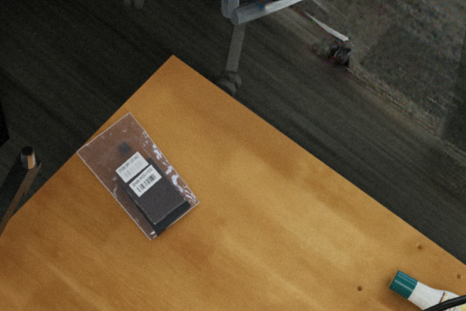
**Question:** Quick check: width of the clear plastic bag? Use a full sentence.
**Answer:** Measured across, the clear plastic bag comes to 0.4 ft.

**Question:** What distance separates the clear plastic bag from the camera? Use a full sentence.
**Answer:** The clear plastic bag lies at roughly 4.6 ft from the camera.

